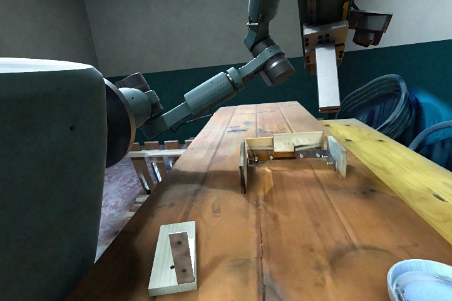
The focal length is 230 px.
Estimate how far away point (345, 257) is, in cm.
28.1
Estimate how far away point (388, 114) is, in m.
1.71
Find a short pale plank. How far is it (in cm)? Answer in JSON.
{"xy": [178, 261], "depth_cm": 24.7}
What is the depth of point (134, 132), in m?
0.39
